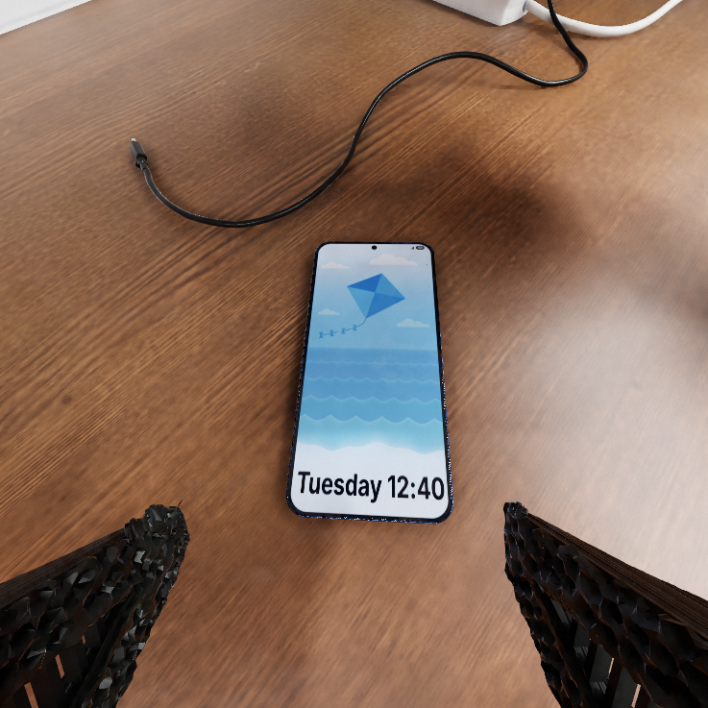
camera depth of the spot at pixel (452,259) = 20.2 cm
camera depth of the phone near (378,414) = 15.3 cm
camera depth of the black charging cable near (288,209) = 20.2 cm
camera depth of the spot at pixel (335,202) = 22.3 cm
